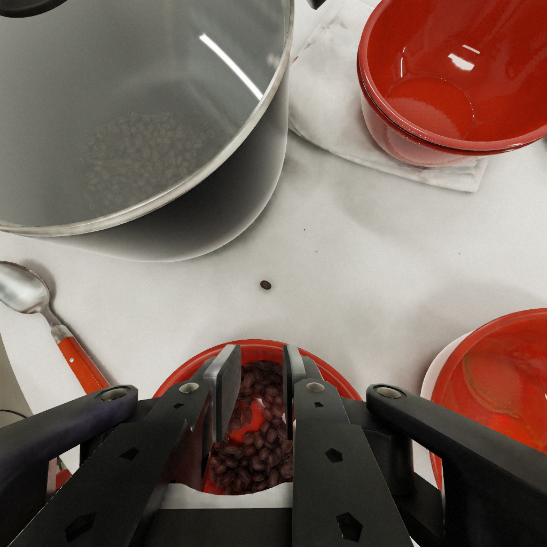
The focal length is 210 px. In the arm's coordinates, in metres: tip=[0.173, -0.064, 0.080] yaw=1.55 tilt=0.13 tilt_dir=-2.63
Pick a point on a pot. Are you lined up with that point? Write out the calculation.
Pot: pixel (221, 222)
Spot straight below the gripper: (267, 349)
Offset right in the image ≈ -0.034 m
Offset up in the image ≈ 0.088 m
Image right, in the arm's axes = (cos(yaw), sin(yaw)) = (cos(1.55), sin(1.55)) = (0.021, 1.000)
Image up, in the arm's axes = (-sin(yaw), cos(yaw)) = (-1.000, 0.021)
Move = offset right × image right + offset up × image up = -0.034 × (0.021, 1.000) + 0.088 × (-1.000, 0.021) = (-0.089, -0.032) m
Target = tip + move = (0.173, -0.064) + (-0.089, -0.032) = (0.084, -0.096) m
Distance to move = √((-0.089)² + (-0.032)²) = 0.095 m
Lined up (within 0.02 m)? 0.095 ≥ 0.02, so no
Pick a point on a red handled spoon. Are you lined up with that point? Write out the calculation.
Red handled spoon: pixel (19, 298)
Spot straight below the gripper: (267, 349)
Offset right in the image ≈ -0.256 m
Offset up in the image ≈ 0.035 m
Image right, in the arm's axes = (cos(yaw), sin(yaw)) = (cos(1.55), sin(1.55)) = (0.021, 1.000)
Image up, in the arm's axes = (-sin(yaw), cos(yaw)) = (-1.000, 0.021)
Move = offset right × image right + offset up × image up = -0.256 × (0.021, 1.000) + 0.035 × (-1.000, 0.021) = (-0.040, -0.255) m
Target = tip + move = (0.173, -0.064) + (-0.040, -0.255) = (0.133, -0.319) m
Distance to move = √((-0.040)² + (-0.255)²) = 0.258 m
Lined up (within 0.02 m)? 0.258 ≥ 0.02, so no
